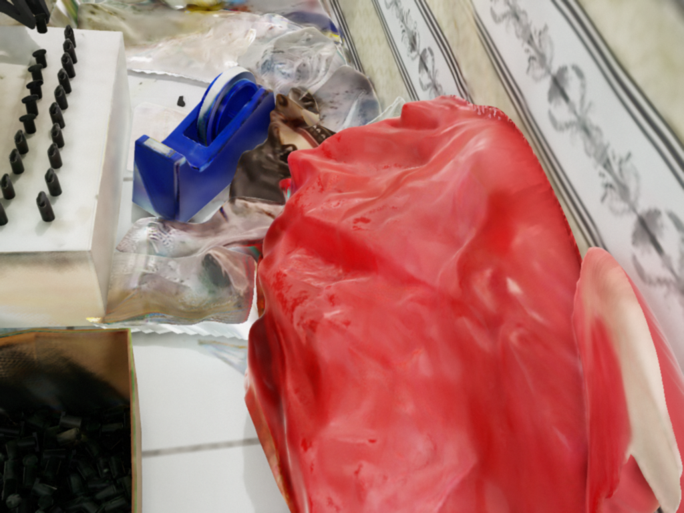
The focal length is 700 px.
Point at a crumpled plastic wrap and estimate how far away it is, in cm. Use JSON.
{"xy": [226, 286], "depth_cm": 62.6}
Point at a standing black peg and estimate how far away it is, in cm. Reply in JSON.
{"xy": [43, 205], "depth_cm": 53.5}
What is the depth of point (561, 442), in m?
0.365
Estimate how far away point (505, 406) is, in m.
0.403
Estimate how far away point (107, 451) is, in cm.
53.2
